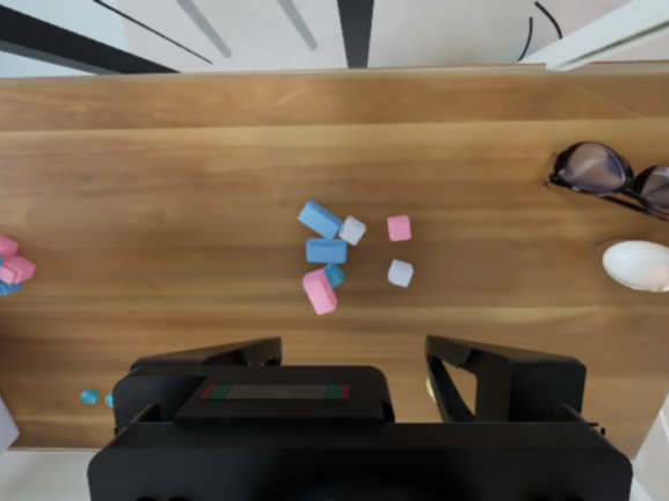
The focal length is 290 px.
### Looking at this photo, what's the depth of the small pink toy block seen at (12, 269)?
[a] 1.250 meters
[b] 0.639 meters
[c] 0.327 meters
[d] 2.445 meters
[c] 0.327 meters

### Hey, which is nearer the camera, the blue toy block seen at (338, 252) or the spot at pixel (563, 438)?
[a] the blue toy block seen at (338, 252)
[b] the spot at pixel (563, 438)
[b] the spot at pixel (563, 438)

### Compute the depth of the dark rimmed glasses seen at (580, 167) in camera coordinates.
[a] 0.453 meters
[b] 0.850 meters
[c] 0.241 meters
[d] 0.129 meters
[c] 0.241 meters

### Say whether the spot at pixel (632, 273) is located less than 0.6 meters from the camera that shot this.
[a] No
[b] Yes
[b] Yes

